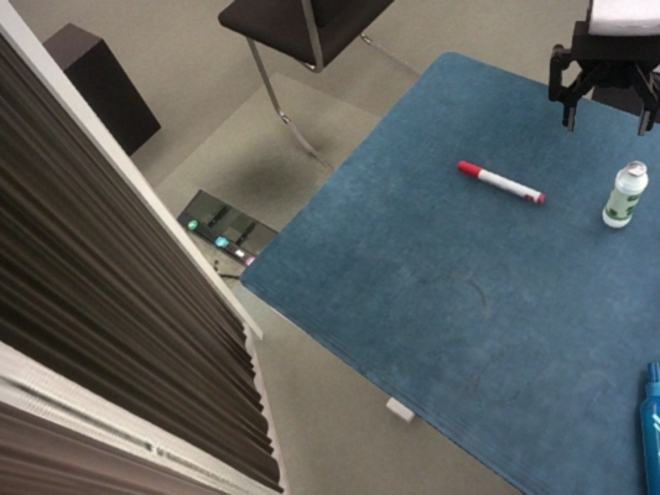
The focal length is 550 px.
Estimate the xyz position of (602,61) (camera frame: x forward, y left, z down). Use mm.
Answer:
(575, -291, -199)

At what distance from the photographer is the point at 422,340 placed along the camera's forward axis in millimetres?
741

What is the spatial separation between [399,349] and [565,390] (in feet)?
0.700

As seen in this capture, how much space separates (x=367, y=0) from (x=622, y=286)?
1.133 meters

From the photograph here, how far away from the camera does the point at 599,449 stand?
24.73 inches

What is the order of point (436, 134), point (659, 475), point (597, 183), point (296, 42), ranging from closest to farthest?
point (659, 475) → point (597, 183) → point (436, 134) → point (296, 42)

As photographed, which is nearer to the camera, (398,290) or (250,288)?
(398,290)

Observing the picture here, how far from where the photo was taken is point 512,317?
28.81 inches

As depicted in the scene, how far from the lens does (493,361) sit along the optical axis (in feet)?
2.318

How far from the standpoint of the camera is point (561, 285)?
2.429ft

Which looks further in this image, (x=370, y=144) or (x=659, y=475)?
(x=370, y=144)

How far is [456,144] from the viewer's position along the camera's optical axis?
903mm

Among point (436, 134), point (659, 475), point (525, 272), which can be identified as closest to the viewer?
point (659, 475)

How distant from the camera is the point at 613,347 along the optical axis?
0.684 meters

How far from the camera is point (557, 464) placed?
0.630 metres

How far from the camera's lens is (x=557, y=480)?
621 millimetres

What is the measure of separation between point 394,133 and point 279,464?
0.809 meters

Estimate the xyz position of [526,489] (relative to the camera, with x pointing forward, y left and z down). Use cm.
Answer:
(62.4, -22.7, 27.9)

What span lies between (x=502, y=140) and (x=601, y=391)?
42.2 centimetres

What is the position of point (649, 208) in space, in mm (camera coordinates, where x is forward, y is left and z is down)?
(771, -458, -56)

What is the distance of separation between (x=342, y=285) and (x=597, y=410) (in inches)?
14.62

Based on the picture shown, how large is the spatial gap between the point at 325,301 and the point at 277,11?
109.7 centimetres

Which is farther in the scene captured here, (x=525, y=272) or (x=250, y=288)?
(x=250, y=288)
